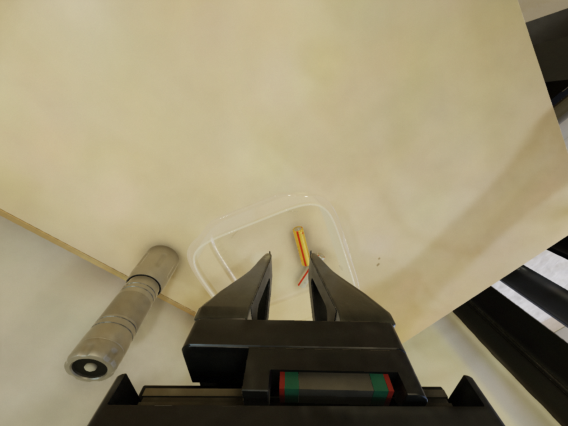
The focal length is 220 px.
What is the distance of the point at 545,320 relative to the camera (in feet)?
3.534

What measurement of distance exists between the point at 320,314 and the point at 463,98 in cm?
21.5

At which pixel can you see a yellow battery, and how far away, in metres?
[303, 247], 0.218 metres

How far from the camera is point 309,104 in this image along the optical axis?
0.177 metres

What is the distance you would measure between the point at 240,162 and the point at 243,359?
0.505 ft

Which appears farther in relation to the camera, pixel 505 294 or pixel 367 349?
pixel 505 294

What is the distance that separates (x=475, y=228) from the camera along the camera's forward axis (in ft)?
0.813

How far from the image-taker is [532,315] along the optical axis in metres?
1.004

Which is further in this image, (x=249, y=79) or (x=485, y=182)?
(x=485, y=182)

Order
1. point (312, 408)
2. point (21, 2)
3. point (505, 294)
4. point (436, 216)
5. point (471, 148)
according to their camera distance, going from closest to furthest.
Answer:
point (312, 408), point (21, 2), point (471, 148), point (436, 216), point (505, 294)

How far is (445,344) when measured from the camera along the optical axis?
1.353ft

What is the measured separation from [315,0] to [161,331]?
0.307m

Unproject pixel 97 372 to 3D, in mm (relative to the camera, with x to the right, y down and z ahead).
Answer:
(-110, 94, 130)

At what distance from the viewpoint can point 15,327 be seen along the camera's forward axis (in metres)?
0.150

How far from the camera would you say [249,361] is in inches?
2.41

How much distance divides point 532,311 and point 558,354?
1.012 m

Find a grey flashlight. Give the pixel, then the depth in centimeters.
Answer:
[145, 283], 17.4 centimeters

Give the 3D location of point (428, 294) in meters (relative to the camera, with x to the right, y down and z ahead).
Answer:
(0.189, 0.106, 0.284)

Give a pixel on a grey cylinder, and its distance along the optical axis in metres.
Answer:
[104,355], 0.125 metres

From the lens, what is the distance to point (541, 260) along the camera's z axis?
0.862m
